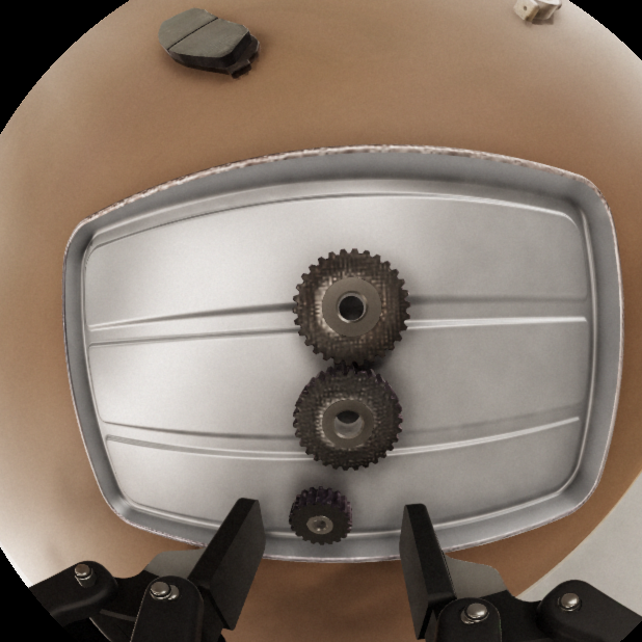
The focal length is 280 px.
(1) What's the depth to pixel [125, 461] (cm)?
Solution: 9.6
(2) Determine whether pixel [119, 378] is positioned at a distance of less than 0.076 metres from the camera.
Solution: No
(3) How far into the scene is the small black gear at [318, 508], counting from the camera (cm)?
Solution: 7.8
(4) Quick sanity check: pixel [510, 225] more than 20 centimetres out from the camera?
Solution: No
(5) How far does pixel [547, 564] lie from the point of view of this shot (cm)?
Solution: 7.9
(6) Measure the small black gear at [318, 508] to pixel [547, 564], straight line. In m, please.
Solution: 0.161
